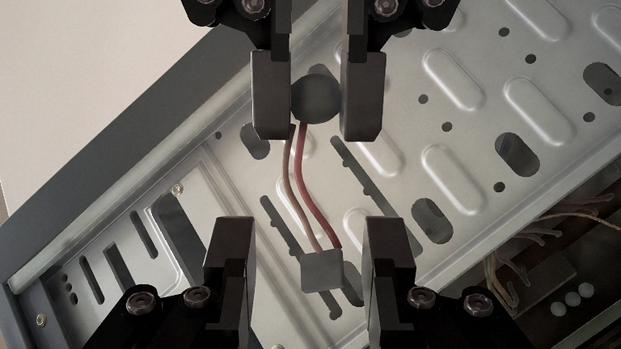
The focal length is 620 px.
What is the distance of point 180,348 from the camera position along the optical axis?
101 millimetres

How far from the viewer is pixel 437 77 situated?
228 millimetres

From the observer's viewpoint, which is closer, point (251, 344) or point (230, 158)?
point (230, 158)

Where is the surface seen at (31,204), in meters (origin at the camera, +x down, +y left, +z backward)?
(0.014, 0.125, -0.279)

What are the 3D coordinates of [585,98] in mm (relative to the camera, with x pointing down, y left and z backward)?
(-25, -92, -207)

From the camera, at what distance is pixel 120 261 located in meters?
0.31

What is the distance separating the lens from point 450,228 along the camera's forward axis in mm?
317

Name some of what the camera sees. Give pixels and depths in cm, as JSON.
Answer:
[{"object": "small dark speaker", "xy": [325, 94], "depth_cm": 14.1}]

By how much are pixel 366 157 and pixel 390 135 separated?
1.2 cm

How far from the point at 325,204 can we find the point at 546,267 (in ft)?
0.48

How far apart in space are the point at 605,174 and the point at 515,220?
0.541 feet

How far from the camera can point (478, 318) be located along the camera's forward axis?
0.349 feet

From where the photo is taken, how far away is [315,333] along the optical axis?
22.4 centimetres

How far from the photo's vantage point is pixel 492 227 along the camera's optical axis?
0.684ft

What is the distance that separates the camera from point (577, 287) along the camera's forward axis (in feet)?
1.07

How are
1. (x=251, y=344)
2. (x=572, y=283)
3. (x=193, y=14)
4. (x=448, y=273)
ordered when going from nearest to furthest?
(x=193, y=14) < (x=448, y=273) < (x=572, y=283) < (x=251, y=344)

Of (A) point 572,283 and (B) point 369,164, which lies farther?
(A) point 572,283

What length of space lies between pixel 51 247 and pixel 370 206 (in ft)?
0.46
